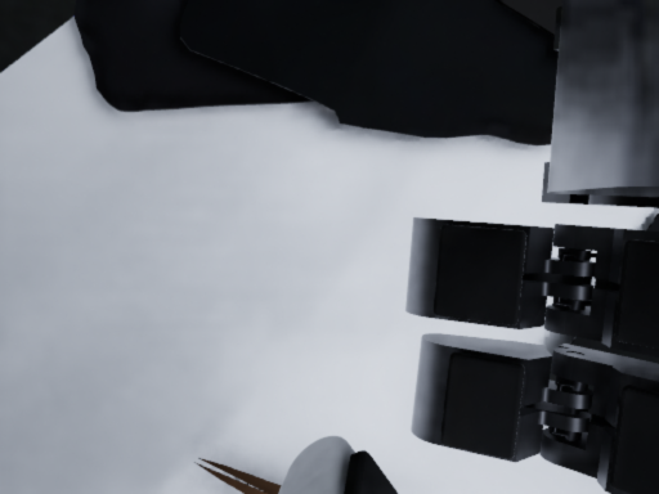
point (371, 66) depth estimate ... 209 millimeters
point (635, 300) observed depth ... 107 millimeters
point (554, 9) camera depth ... 231 millimeters
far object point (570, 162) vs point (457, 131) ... point (457, 131)
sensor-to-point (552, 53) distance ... 233 millimeters
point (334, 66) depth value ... 207 millimeters
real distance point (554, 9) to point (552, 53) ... 18 millimeters
